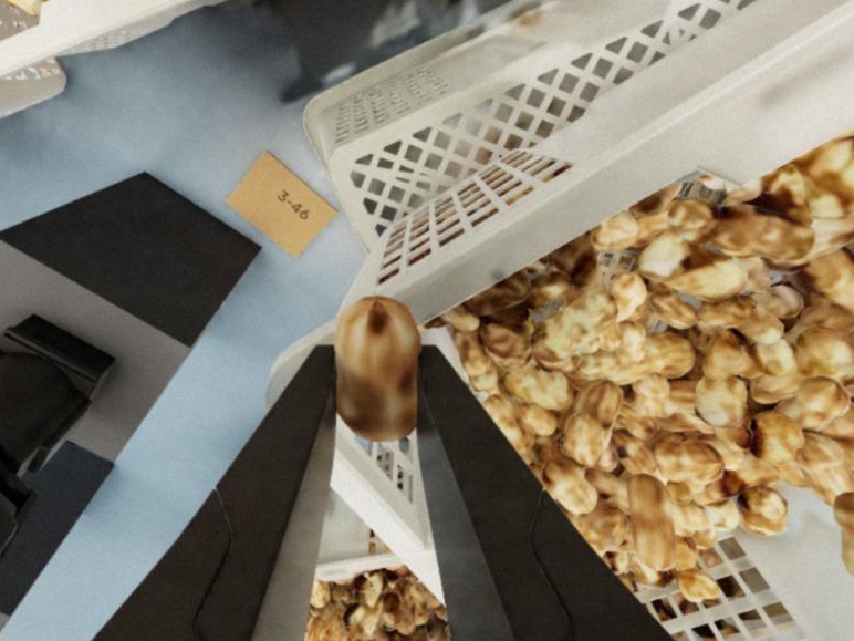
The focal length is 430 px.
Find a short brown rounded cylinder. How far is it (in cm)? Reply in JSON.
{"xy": [370, 341], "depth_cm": 7.7}
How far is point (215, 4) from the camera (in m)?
0.380
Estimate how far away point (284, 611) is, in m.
0.052
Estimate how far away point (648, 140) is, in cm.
9.6
